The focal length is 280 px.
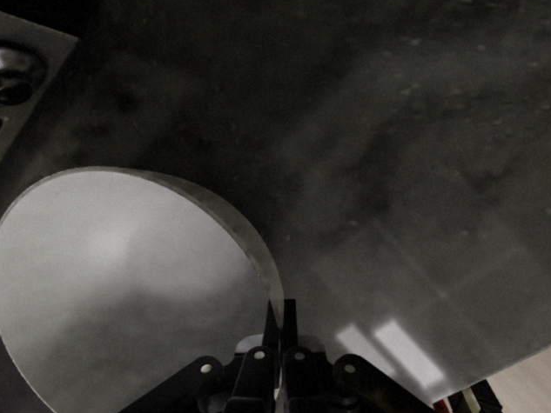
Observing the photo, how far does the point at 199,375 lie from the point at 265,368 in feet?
0.076

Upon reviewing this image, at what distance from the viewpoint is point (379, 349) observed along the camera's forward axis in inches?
8.53

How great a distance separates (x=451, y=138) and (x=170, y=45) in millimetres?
196

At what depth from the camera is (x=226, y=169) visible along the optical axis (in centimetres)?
20.6

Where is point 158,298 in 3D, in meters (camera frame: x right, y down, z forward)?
(-0.090, 0.072, 0.222)

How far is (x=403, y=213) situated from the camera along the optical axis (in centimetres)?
18.4

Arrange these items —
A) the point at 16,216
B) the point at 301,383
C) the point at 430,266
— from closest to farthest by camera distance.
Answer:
the point at 301,383, the point at 16,216, the point at 430,266

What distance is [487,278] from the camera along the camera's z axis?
0.598ft

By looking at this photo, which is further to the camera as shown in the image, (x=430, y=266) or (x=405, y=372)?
(x=405, y=372)

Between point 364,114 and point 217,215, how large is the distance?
116 mm

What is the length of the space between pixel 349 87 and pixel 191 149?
0.121 metres

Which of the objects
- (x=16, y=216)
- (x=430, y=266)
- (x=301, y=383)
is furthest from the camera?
(x=430, y=266)

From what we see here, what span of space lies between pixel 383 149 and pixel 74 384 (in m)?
0.252

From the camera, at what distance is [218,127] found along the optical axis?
0.654 ft

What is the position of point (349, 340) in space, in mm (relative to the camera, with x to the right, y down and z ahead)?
(60, 107, 221)

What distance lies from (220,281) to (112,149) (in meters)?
0.136

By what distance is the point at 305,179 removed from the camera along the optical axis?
194mm

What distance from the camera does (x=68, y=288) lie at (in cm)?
20.0

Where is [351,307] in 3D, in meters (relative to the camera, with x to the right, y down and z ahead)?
(0.059, 0.078, 0.213)

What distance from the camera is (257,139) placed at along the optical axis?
195 mm

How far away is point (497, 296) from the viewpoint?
18.4 cm

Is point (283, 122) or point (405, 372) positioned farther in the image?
point (405, 372)

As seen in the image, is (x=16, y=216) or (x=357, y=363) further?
(x=16, y=216)
